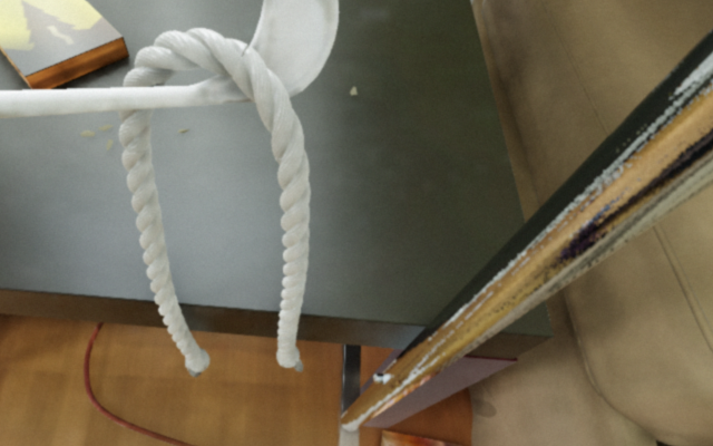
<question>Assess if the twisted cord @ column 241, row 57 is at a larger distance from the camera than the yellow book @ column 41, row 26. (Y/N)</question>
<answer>N</answer>
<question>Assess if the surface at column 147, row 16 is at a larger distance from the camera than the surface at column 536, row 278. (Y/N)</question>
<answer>Y</answer>
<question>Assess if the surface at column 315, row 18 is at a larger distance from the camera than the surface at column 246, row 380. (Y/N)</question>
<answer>N</answer>
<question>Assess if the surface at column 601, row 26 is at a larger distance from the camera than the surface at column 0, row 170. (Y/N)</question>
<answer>Y</answer>
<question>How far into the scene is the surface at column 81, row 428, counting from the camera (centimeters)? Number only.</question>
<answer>53.4</answer>
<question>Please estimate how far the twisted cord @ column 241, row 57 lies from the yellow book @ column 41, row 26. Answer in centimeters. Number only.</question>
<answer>34.3</answer>
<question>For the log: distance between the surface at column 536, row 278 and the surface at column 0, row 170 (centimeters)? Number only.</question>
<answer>35.5</answer>
